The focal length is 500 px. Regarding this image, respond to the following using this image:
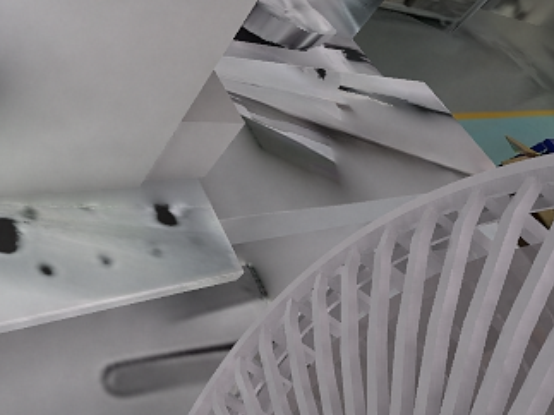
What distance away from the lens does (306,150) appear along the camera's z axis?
309 millimetres

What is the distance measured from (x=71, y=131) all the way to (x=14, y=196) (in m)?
0.034

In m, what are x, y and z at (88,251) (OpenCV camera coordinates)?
(-0.064, 0.015, 0.161)

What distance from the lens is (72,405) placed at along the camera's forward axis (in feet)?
0.571

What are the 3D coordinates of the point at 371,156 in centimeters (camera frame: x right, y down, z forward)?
(6.2, -3.5, 35.0)

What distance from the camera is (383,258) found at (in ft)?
0.328

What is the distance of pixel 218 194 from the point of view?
0.789 ft

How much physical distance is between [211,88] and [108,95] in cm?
6.3

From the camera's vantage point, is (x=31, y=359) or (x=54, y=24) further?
(x=31, y=359)

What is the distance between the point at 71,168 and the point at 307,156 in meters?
0.171

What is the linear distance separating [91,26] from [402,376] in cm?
10.1

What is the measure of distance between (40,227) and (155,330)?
0.250 feet

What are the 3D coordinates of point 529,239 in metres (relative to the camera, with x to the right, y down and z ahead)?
(0.047, 0.006, 0.105)

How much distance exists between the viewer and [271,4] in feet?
1.233

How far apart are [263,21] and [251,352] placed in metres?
0.315

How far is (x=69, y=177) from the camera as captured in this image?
16.3cm

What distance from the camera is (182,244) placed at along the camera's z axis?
0.187m

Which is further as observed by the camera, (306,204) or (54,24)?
(306,204)

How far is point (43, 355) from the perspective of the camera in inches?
6.97

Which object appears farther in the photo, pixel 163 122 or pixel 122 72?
pixel 163 122

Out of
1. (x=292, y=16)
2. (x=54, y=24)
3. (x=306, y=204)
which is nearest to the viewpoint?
(x=54, y=24)

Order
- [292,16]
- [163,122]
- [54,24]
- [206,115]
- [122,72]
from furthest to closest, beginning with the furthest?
[292,16] > [206,115] > [163,122] > [122,72] > [54,24]

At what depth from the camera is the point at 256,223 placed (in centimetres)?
25.7
